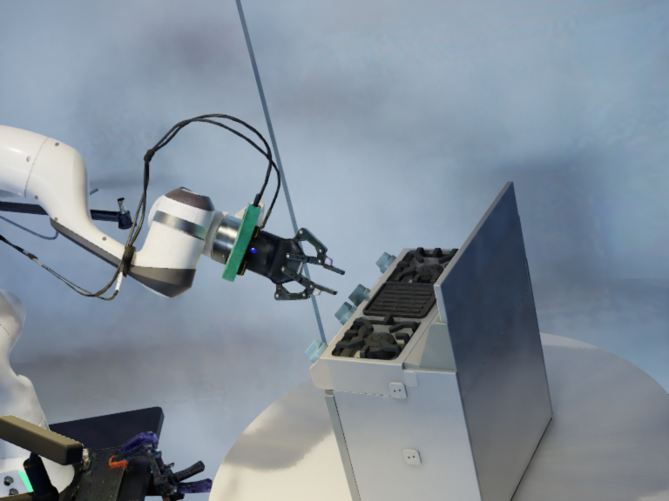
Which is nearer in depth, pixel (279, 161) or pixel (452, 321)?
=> pixel (452, 321)
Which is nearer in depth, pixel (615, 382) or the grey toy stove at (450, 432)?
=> the grey toy stove at (450, 432)
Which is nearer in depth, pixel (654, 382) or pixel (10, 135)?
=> pixel (10, 135)
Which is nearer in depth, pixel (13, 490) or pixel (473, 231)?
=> pixel (473, 231)
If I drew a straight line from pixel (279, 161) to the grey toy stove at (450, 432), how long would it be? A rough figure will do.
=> 1.1 m
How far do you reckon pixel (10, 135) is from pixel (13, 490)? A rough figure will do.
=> 0.7 m
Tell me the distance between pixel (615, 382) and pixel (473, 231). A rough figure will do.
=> 0.6 m
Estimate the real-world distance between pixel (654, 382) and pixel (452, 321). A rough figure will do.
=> 0.7 m
